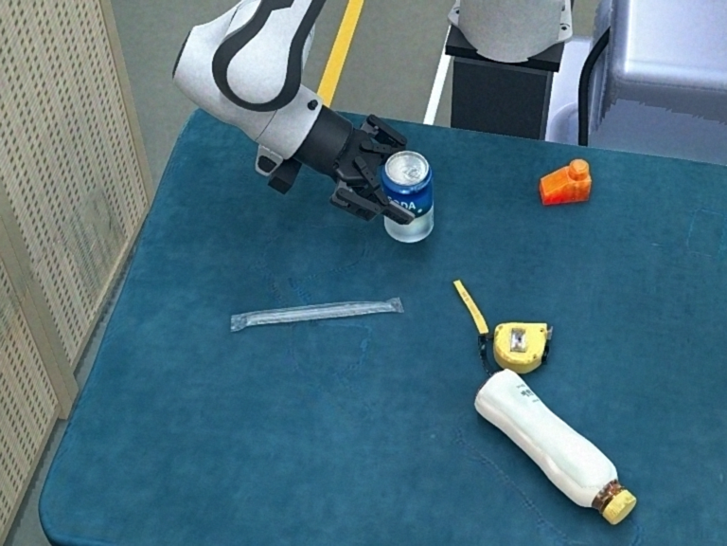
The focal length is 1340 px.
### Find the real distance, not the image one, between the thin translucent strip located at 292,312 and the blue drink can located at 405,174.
approx. 23 centimetres

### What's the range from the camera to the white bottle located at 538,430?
approx. 155 centimetres

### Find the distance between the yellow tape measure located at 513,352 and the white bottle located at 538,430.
approx. 13 centimetres

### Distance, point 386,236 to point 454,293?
approx. 13 centimetres

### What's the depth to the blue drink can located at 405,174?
approx. 164 centimetres

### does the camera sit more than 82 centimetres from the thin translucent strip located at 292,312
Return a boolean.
true

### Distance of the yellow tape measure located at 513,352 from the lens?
approx. 164 centimetres

